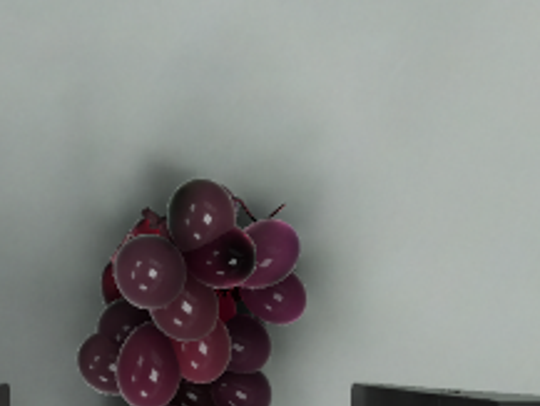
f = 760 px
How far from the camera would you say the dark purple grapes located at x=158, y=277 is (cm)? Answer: Around 18.5 centimetres.
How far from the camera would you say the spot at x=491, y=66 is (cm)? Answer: Around 24.1 centimetres.
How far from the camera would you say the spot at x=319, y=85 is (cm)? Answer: Around 22.9 centimetres.
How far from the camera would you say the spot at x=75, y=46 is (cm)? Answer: Around 20.8 centimetres.
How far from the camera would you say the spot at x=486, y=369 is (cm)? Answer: Around 27.6 centimetres.
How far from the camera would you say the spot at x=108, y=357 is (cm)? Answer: Around 20.7 centimetres.
